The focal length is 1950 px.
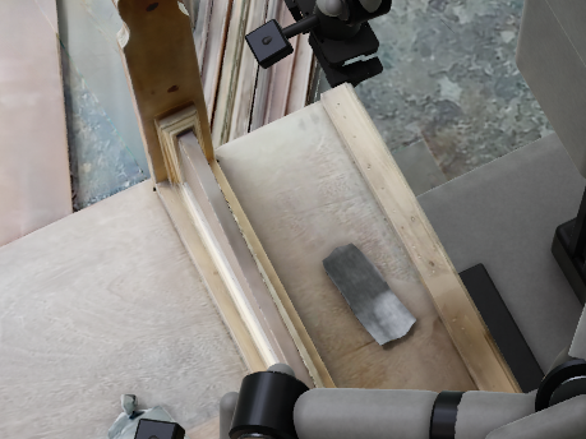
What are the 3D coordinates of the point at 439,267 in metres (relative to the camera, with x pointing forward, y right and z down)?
(2.003, 0.151, 0.049)

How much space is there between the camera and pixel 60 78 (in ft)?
6.971

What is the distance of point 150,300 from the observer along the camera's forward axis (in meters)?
2.020

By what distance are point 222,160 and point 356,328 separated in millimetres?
235

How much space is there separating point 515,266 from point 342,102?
0.666 metres

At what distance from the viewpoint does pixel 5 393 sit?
1.988m

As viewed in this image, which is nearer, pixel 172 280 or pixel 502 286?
pixel 172 280

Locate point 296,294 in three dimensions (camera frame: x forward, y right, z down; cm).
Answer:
(201.7, 0.4, 7.7)

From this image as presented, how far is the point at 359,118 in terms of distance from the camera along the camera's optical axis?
2069 mm

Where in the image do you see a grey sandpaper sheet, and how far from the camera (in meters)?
(374, 304), 2.005 meters

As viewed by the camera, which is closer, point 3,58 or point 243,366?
point 243,366

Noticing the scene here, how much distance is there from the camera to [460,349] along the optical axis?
1.975m

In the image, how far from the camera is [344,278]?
2.016 metres

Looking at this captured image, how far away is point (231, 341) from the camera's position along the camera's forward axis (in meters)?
2.002

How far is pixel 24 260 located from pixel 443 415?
60.1 cm

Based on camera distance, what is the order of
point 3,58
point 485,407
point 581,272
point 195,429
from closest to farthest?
1. point 485,407
2. point 195,429
3. point 3,58
4. point 581,272

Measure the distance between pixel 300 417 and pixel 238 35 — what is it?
137.3 centimetres

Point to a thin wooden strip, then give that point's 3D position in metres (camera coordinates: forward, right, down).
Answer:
(236, 12), at (2.962, -0.085, -0.315)

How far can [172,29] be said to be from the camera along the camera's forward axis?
1.777 metres
